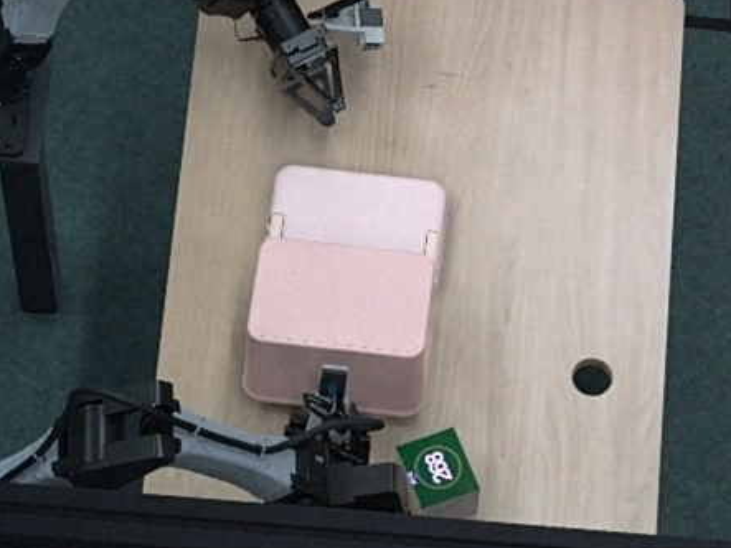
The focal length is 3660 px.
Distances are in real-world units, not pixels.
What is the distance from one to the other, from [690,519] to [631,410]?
627 mm

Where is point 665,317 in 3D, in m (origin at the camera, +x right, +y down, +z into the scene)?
(0.361, 0.053, 4.393)

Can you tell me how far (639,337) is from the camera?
4.38m

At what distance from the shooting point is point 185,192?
4456 mm

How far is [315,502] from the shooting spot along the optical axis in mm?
4047

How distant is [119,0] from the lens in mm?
5268

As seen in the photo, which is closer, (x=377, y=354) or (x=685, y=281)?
(x=377, y=354)

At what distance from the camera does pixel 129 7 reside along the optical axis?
5263 millimetres

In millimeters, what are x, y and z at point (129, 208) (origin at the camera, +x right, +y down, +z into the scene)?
(-330, -91, 5121)

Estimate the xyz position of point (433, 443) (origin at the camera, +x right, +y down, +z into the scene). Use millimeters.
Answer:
(78, 196, 4233)

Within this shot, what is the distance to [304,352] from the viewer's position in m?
4.22

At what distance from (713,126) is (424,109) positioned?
0.80 m

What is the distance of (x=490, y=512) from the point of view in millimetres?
4278

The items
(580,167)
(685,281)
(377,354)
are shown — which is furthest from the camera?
(685,281)

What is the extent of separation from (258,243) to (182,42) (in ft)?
2.87

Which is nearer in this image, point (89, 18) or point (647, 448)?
point (647, 448)

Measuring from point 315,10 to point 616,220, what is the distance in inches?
17.52

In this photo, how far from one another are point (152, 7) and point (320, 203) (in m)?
0.93

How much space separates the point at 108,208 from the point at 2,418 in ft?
1.14

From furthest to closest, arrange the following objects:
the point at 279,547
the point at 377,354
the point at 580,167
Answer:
the point at 580,167, the point at 377,354, the point at 279,547

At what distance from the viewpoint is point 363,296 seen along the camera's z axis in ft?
13.93

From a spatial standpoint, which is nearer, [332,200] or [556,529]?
[556,529]

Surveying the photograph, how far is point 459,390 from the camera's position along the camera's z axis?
4346 mm
